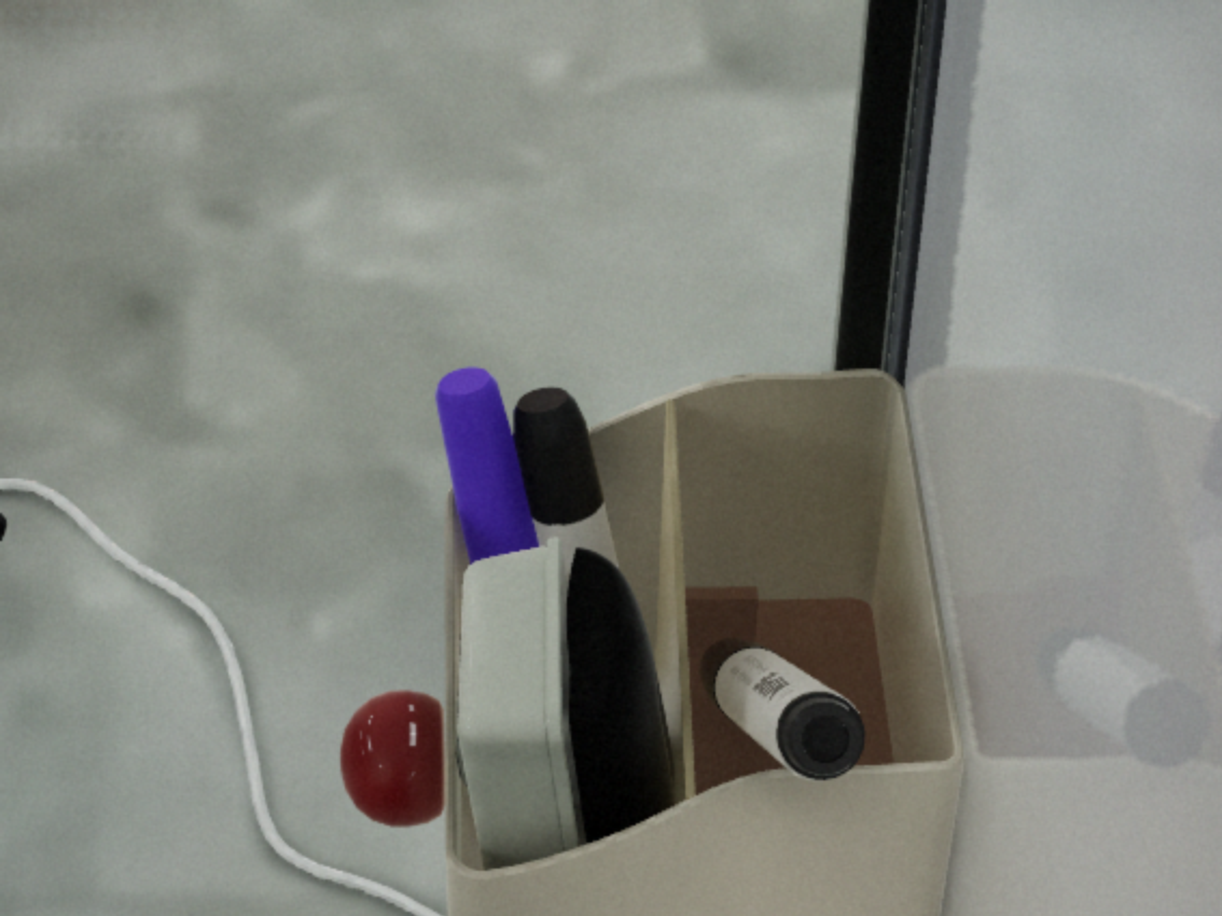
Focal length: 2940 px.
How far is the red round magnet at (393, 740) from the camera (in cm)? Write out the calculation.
Real span ≈ 3.0 cm
Edges: (393, 689), (393, 827)
Span in pixels = 827 − 689 = 138 px
Depth = focal length × real span ÷ span in pixels = 2940 × 3.0 ÷ 138 = 63.9 cm
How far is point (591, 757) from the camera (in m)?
0.577
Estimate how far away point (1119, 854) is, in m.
0.441
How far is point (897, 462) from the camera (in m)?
0.659
